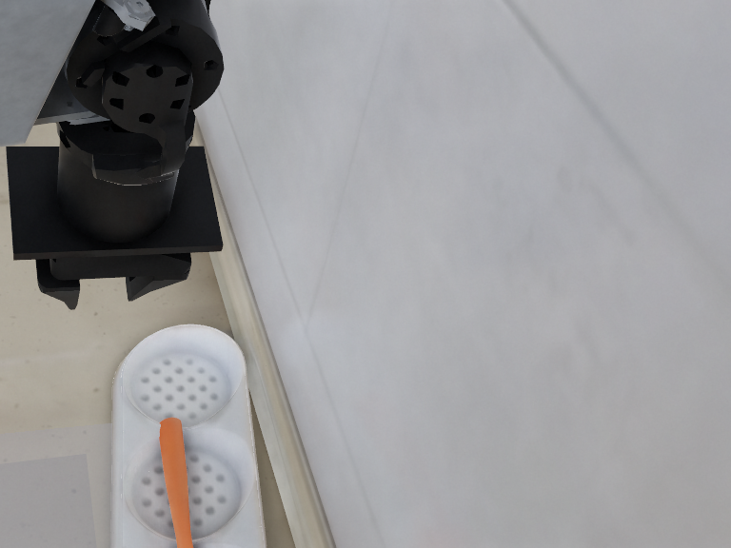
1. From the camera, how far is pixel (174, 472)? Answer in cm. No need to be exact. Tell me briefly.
The z-distance from the camera to pixel (174, 472) is 65 centimetres.
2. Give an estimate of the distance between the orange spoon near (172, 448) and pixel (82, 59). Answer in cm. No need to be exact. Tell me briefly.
A straight line from the orange spoon near (172, 448) to pixel (82, 59) would be 37 centimetres long.
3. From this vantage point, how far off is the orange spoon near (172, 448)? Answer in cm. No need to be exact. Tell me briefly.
In camera coordinates, the orange spoon near (172, 448) has a depth of 66 centimetres.
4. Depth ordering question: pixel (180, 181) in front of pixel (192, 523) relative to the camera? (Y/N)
Y
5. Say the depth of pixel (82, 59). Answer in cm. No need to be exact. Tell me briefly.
Along the camera's viewing axis, pixel (82, 59) is 36 centimetres out.
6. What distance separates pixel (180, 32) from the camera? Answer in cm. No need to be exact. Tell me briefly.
The estimated depth of pixel (180, 32) from the camera is 36 centimetres.
